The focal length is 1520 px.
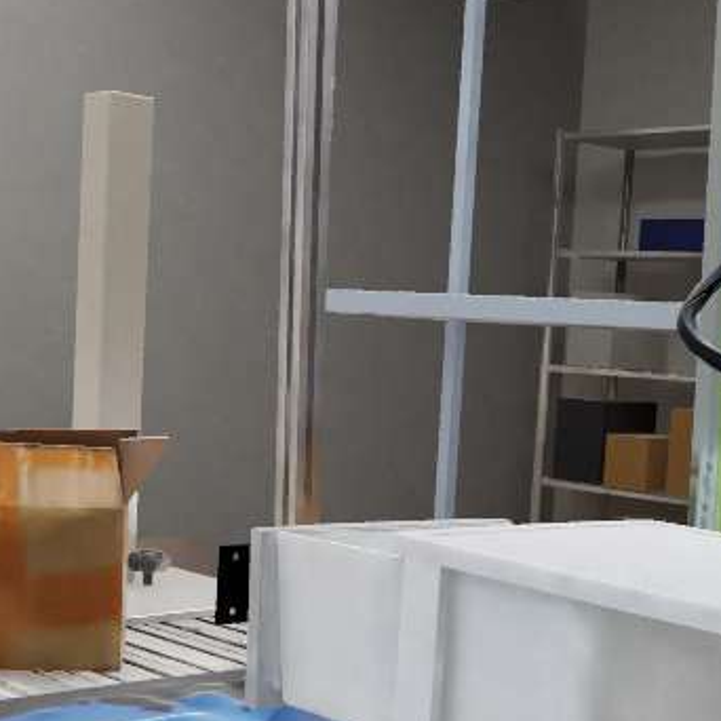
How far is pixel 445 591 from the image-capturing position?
0.64 meters

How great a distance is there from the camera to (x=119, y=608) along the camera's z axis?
4.039 ft

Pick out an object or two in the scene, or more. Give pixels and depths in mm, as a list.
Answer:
- open carton (51, 559): 1224 mm

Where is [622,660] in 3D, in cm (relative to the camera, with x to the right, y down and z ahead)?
(10.5, 12.0, 59.8)

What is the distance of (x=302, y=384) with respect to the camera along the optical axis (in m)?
1.36

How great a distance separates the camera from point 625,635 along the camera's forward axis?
0.60 m

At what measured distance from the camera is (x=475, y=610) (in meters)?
0.63

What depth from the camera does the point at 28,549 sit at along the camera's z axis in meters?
1.22

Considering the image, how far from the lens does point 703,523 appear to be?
78.59 inches

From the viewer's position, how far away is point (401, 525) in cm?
79.8
